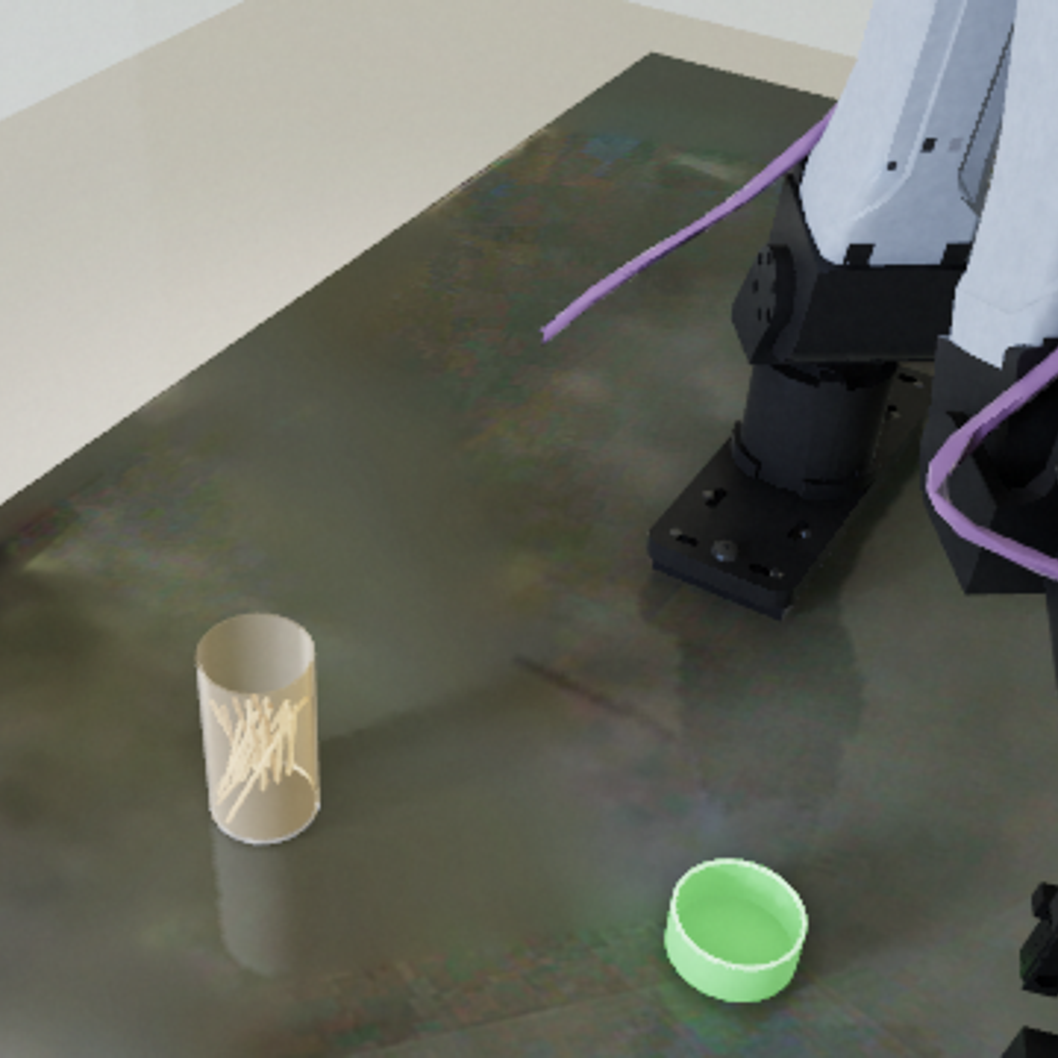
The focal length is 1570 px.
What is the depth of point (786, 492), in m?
0.72
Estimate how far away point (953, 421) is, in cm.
47.0
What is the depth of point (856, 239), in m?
0.61
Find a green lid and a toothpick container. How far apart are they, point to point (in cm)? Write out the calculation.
Green lid: at (759, 918), depth ≈ 56.3 cm
Toothpick container: at (260, 780), depth ≈ 56.4 cm
Offset across the image ≈ 18.6 cm
Depth offset = 56.4 − 56.3 = 0.1 cm
Straight-line distance = √(offset across the image² + depth offset²) = √(18.6² + 0.1²) = 18.6 cm
